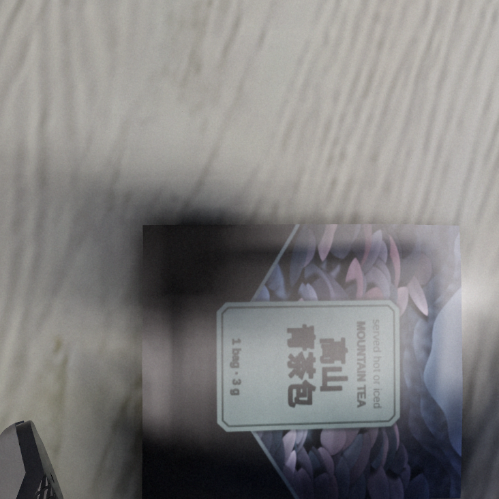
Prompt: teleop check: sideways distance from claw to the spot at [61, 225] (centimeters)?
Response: left by 8.1 cm

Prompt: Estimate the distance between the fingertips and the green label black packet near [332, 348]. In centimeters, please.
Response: 4.6 cm

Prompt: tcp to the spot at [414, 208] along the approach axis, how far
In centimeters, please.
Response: 6.7 cm

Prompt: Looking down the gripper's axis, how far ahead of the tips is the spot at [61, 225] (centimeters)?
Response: 5.9 cm

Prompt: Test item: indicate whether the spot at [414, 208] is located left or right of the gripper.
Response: right

